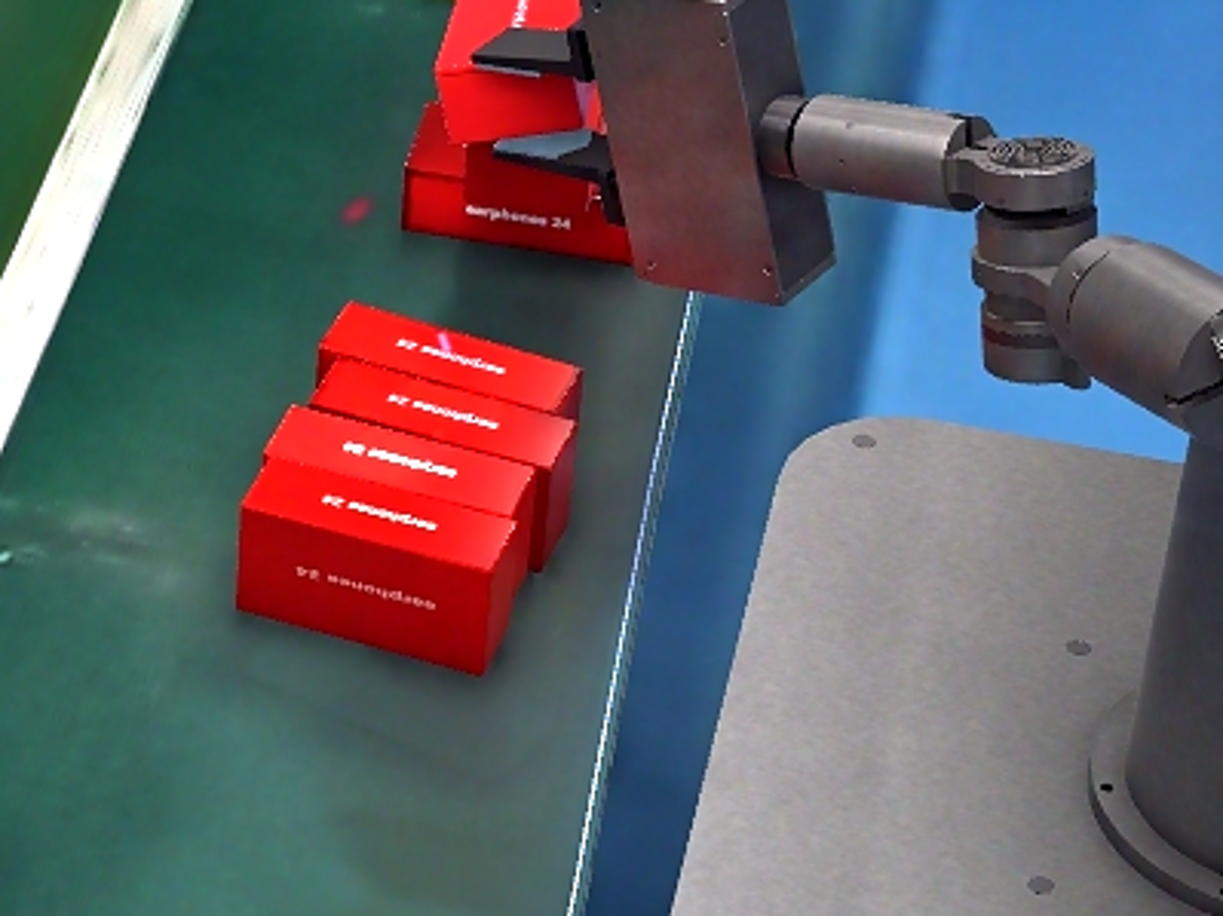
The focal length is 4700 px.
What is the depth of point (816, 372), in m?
3.36
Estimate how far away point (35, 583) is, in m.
2.21
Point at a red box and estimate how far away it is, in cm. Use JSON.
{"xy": [488, 372], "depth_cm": 224.5}
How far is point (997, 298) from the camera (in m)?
2.00
